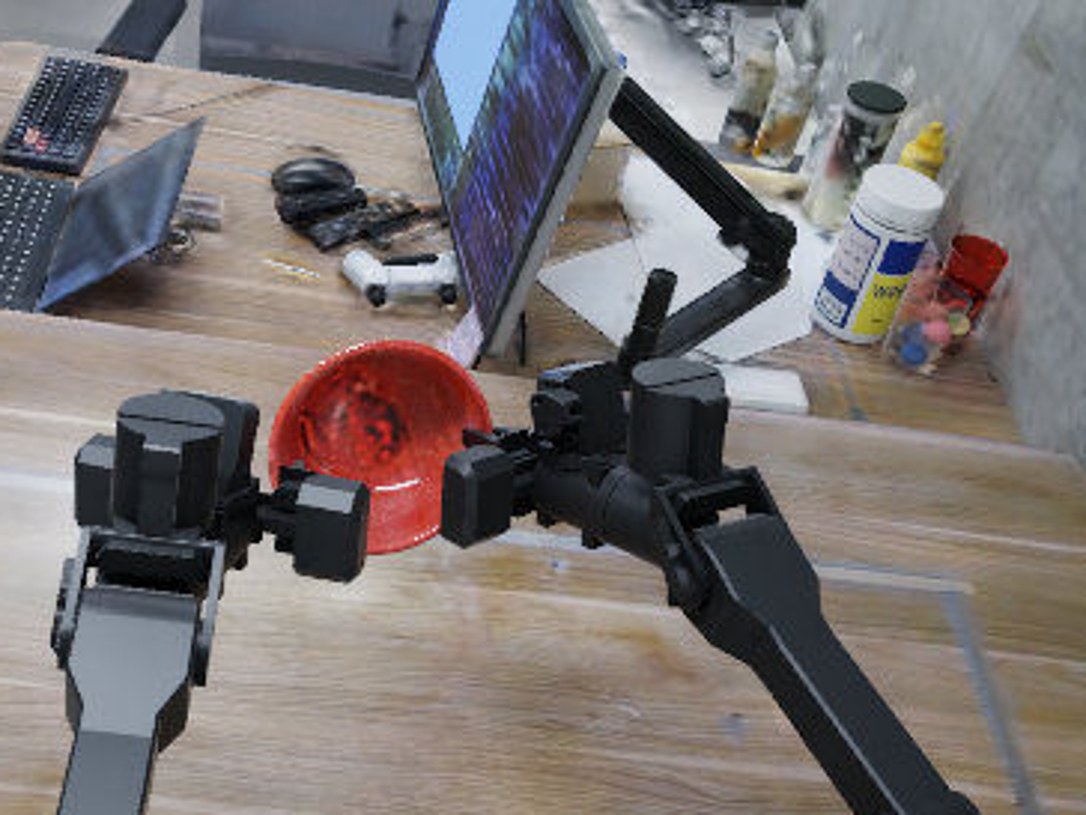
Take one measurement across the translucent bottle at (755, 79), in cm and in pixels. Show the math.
True size ≈ 19.7 cm
Opposite edges: (732, 151), (772, 31)
Size in the image = √((772 − 732)² + (151 − 31)²) = 126 px
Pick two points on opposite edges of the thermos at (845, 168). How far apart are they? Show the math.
True size ≈ 22.5 cm
Opposite edges: (820, 229), (882, 84)
Size in the image = √((882 − 820)² + (229 − 84)²) = 158 px
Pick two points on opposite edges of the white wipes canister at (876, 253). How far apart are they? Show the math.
True size ≈ 23.8 cm
Opposite edges: (841, 339), (911, 170)
Size in the image = √((911 − 841)² + (339 − 170)²) = 183 px
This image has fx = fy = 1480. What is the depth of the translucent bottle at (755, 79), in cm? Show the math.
Depth = focal length × true size / size in the image = 1480 × 19.7 / 126 = 231.4 cm
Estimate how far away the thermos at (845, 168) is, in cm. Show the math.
Depth = focal length × true size / size in the image = 1480 × 22.5 / 158 = 210.8 cm
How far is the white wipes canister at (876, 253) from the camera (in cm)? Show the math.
Depth = focal length × true size / size in the image = 1480 × 23.8 / 183 = 192.5 cm
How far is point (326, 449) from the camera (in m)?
1.09
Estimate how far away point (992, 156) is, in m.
2.09
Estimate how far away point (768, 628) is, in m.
0.84
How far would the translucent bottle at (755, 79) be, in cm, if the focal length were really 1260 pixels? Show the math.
Depth = focal length × true size / size in the image = 1260 × 19.7 / 126 = 197.0 cm
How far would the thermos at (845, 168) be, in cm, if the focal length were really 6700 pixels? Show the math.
Depth = focal length × true size / size in the image = 6700 × 22.5 / 158 = 954.1 cm
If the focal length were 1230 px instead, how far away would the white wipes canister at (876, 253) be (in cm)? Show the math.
Depth = focal length × true size / size in the image = 1230 × 23.8 / 183 = 160.0 cm
